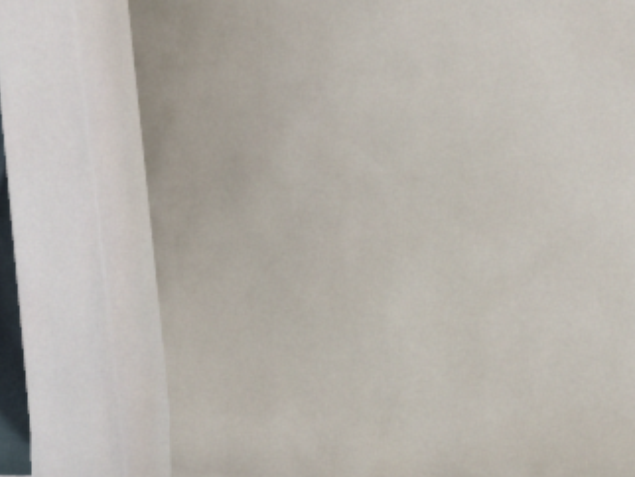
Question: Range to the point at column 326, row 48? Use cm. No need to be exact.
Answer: 23

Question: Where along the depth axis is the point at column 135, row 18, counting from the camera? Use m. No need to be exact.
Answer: 0.23

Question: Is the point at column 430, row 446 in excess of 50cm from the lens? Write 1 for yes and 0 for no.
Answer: 0

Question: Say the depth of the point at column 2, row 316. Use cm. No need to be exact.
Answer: 16

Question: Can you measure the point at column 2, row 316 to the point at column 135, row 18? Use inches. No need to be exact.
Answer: 4

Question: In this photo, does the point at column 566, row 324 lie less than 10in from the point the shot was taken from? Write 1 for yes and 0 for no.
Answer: 1

